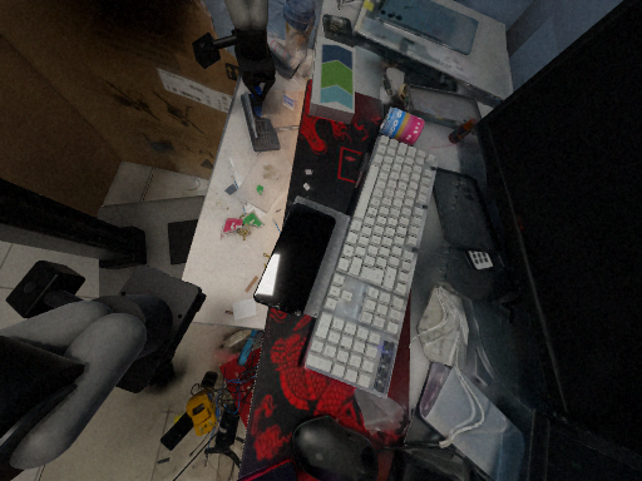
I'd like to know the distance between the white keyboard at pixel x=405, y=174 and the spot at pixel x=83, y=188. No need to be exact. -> I get 143 cm.
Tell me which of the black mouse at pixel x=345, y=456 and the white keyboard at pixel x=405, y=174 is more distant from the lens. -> It would be the white keyboard.
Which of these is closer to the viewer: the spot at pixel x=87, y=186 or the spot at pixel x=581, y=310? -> The closer one is the spot at pixel x=581, y=310.
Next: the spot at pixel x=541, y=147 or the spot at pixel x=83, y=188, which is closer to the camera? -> The spot at pixel x=541, y=147, by the look of it.
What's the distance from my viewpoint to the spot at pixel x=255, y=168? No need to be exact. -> Close to 52 cm.
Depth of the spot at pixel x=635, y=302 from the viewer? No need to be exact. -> The spot at pixel x=635, y=302 sits about 23 cm away.
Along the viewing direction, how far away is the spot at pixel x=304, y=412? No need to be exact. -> About 30 cm.
